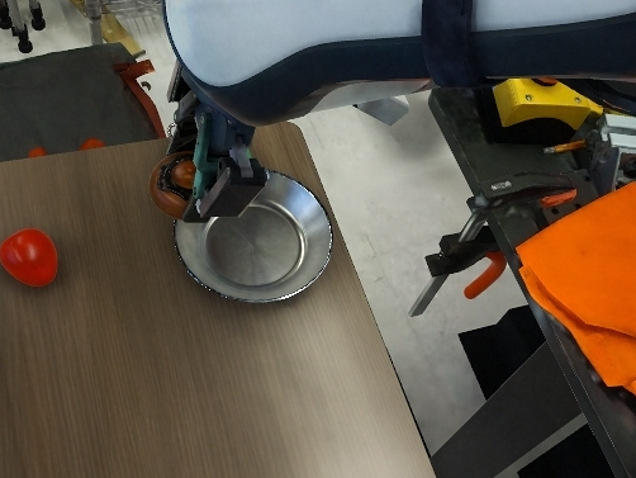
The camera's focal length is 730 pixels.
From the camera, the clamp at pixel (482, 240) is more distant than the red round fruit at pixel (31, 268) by 4.5 in.
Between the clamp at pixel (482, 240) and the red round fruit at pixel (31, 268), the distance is 15.6 in.
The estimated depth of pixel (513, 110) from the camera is 26.1 in.
